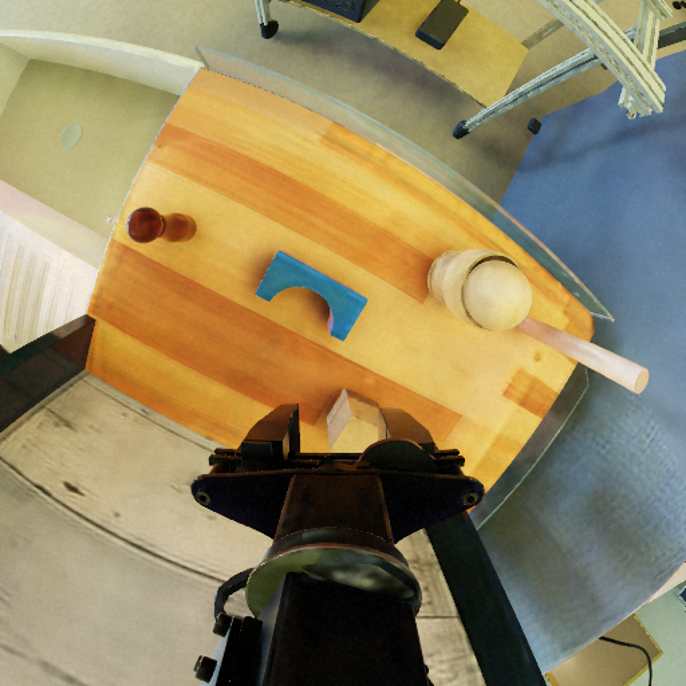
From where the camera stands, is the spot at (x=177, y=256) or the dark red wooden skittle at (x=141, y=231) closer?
the dark red wooden skittle at (x=141, y=231)
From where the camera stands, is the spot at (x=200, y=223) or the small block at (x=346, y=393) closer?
the spot at (x=200, y=223)
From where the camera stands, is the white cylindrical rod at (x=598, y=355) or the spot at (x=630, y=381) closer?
the spot at (x=630, y=381)
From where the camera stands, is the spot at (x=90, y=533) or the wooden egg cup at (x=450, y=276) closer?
the spot at (x=90, y=533)
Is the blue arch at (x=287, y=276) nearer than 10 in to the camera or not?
yes
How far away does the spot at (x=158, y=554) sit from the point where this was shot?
131 mm
